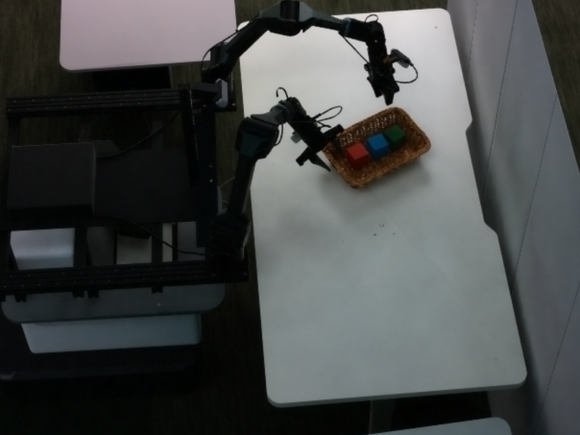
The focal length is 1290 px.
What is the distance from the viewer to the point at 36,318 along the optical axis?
3.902 metres

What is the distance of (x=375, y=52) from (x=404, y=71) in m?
0.375

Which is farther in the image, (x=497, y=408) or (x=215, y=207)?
(x=497, y=408)

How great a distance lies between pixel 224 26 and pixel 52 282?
1.392 metres

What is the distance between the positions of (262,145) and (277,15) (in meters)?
0.474

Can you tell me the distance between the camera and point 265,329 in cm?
354.7

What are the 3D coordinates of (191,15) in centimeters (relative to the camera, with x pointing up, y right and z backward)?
(72.2, -35.2, -462.7)

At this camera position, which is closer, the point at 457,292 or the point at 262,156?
the point at 262,156

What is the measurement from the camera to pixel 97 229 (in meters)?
4.092

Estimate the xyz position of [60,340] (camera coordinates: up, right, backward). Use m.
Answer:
(-0.388, -0.726, -4.081)

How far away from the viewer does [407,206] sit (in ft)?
12.415

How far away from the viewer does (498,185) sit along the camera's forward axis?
12.419 ft

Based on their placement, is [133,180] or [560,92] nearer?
[133,180]

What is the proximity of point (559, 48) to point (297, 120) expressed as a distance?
6.239ft

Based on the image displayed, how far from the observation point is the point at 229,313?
4458 mm

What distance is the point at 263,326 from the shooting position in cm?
355.3

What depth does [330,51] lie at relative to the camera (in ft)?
13.615
